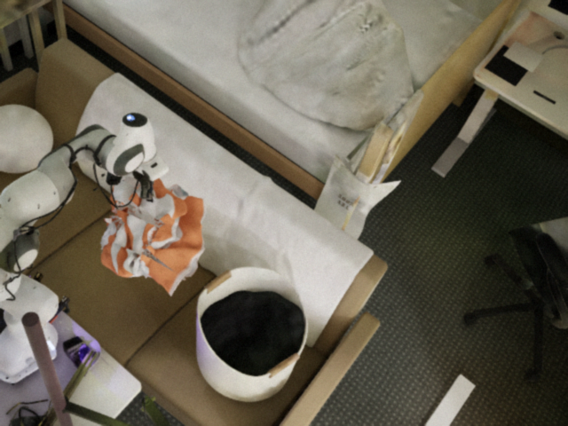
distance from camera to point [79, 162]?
Point [79, 162] is at a depth of 9.4 feet.

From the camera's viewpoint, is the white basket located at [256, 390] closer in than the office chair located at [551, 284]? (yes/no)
Yes

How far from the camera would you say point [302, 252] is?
Point [302, 252] has a depth from the camera of 7.9 feet.

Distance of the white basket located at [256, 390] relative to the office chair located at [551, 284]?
The office chair located at [551, 284] and the white basket located at [256, 390] are 4.4 feet apart.

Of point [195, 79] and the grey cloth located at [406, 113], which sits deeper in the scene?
As for point [195, 79] and the grey cloth located at [406, 113], the farther away is point [195, 79].

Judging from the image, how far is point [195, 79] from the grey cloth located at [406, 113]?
Going straight from point [195, 79] to the grey cloth located at [406, 113] covers 3.5 feet.

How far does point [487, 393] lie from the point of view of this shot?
Point [487, 393] sits 10.1 feet from the camera.

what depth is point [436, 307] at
Point [436, 307] appears at a camera distance of 10.8 feet.

